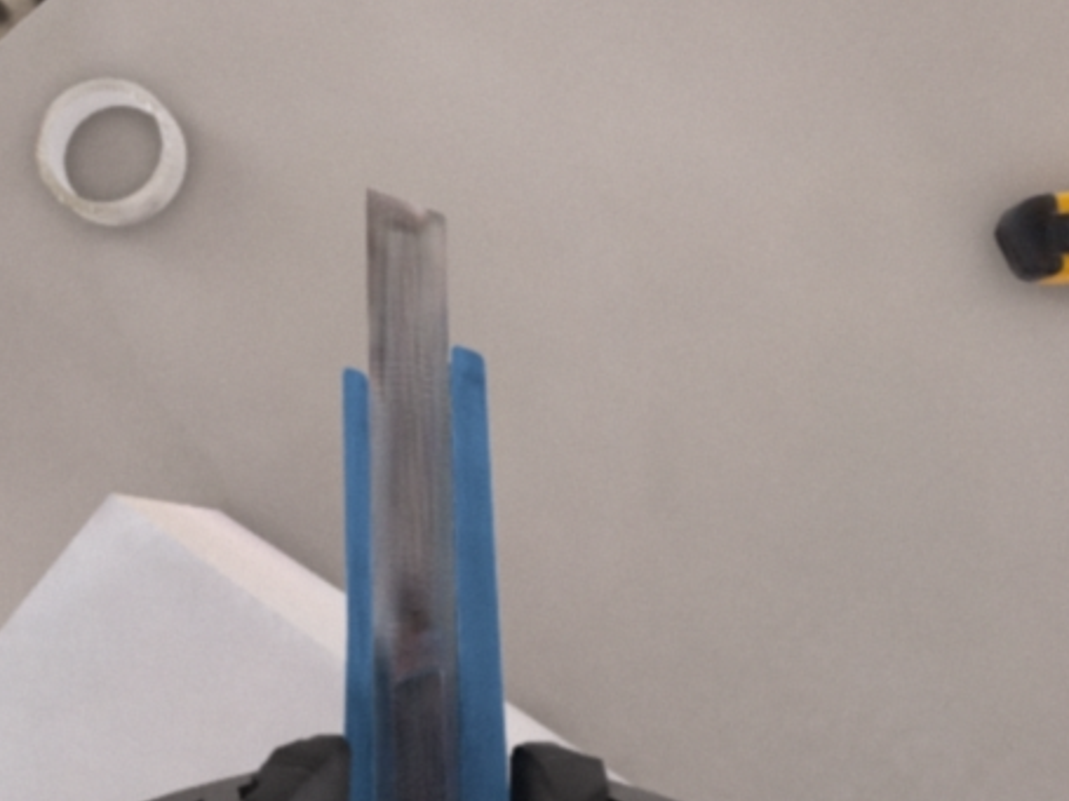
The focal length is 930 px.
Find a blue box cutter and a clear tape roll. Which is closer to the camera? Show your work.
Blue box cutter: at (400, 510), depth: about 11.1 cm
Clear tape roll: at (151, 193), depth: about 29.6 cm
Depths: 11.1 < 29.6
Answer: blue box cutter
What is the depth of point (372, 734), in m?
0.11
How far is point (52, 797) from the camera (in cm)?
17.6
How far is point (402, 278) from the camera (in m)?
0.11
